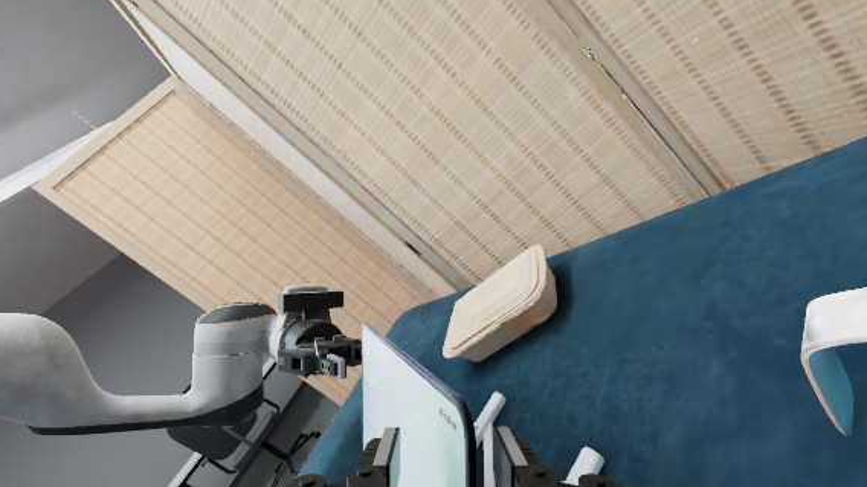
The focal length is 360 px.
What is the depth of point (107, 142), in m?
1.02
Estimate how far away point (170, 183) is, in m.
1.07
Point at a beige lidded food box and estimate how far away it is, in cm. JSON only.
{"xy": [531, 313], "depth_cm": 42.9}
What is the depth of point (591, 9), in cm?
51.3
